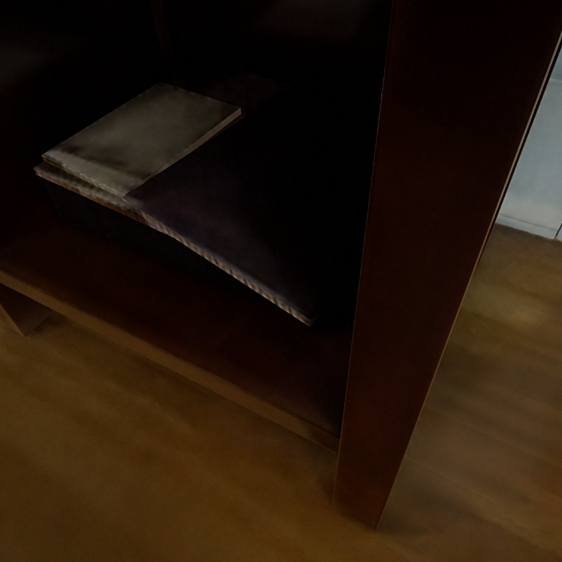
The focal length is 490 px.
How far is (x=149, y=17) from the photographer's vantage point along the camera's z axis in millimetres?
573

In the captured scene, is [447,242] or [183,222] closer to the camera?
[447,242]

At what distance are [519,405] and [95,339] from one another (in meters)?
0.445

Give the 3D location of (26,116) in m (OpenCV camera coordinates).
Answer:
(-0.249, -0.161, 0.477)

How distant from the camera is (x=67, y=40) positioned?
488mm

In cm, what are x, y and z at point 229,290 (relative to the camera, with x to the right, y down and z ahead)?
(-4.4, 0.8, 41.8)

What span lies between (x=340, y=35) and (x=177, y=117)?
194 mm

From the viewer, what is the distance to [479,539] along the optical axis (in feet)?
1.322

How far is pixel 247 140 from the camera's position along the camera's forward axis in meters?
0.419

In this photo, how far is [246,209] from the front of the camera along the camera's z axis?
0.365m

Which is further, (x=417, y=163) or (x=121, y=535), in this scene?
(x=121, y=535)

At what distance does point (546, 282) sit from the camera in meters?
0.579

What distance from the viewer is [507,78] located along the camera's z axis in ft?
0.401

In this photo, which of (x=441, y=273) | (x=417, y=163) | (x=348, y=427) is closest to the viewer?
(x=417, y=163)

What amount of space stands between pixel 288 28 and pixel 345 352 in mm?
362

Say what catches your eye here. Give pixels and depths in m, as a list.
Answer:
- booklet (123, 143): 0.428 m
- magazine (285, 172): 0.393 m

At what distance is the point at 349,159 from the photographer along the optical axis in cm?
40.5

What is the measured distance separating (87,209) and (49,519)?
0.894 feet
